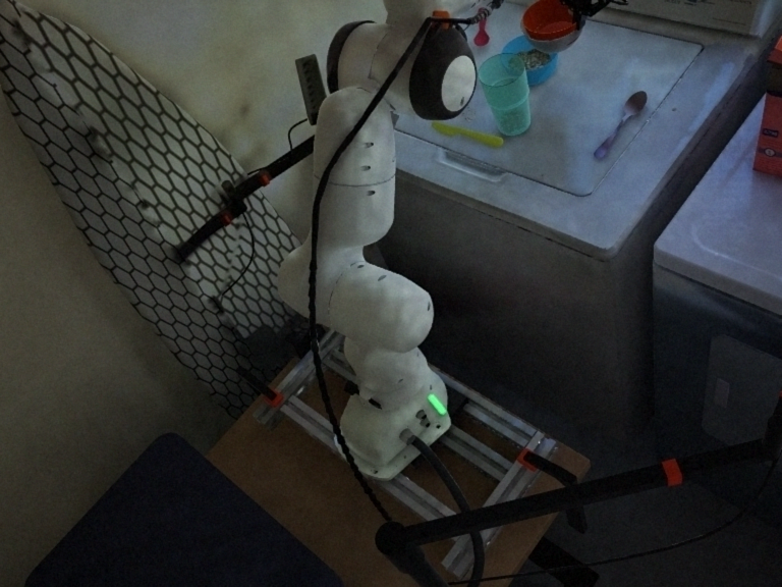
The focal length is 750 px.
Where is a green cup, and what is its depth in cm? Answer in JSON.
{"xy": [508, 105], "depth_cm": 139.0}
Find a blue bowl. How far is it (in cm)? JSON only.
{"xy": [534, 78], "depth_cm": 150.5}
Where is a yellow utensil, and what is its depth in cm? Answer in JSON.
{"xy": [489, 139], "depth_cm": 147.6}
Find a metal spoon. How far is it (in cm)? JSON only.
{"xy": [636, 107], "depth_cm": 141.9}
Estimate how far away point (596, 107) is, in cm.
144.9
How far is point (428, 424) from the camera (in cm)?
128.1
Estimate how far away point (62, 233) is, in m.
1.32
